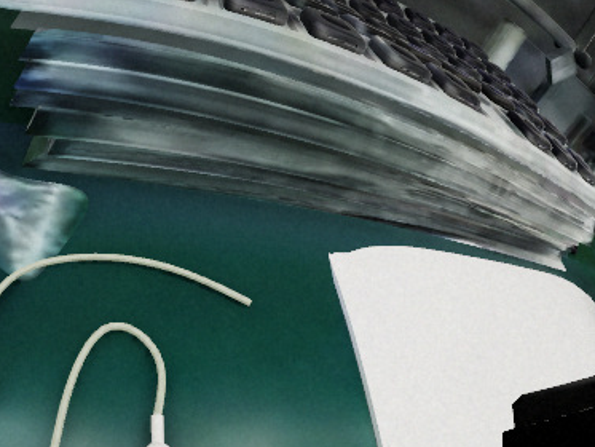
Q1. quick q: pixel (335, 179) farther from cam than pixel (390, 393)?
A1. Yes.

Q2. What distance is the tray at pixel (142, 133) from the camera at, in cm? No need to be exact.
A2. 23

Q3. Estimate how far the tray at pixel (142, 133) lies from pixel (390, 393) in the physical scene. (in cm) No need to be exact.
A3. 21

